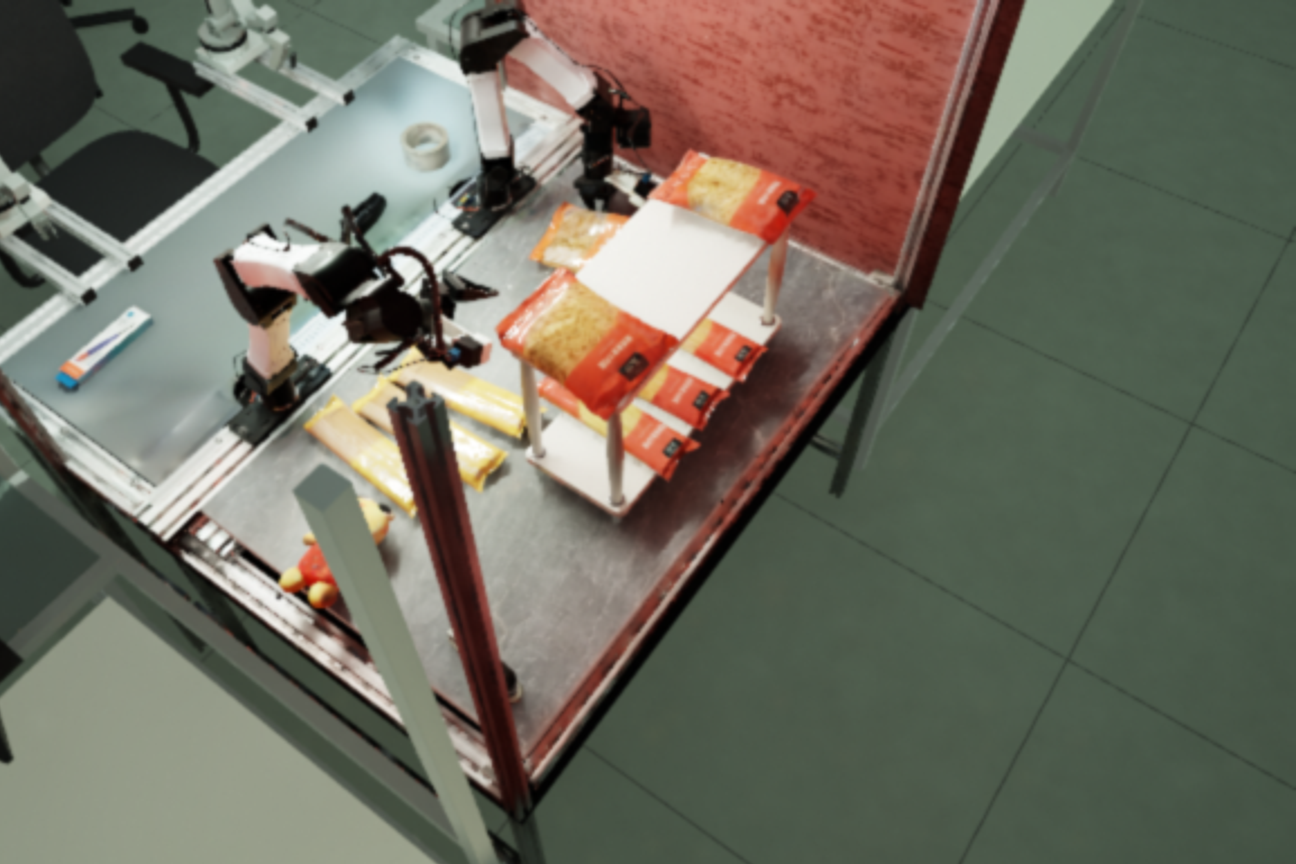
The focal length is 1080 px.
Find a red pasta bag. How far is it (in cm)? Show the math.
Pixel: (589, 351)
Edges: (553, 379), (610, 302)
Size in the image = √((610 − 553)² + (379 − 302)²) = 96 px
True size ≈ 14.1 cm
Depth = focal length × true size ÷ size in the image = 1080 × 14.1 ÷ 96 = 158.6 cm
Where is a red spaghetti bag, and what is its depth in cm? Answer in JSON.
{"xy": [654, 440], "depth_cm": 175.8}
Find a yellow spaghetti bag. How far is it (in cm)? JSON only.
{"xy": [356, 445], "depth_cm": 185.6}
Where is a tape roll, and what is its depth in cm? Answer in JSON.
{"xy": [421, 131], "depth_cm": 228.7}
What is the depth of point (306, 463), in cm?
186.7
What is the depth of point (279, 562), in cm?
175.9
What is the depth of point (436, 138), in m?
2.297
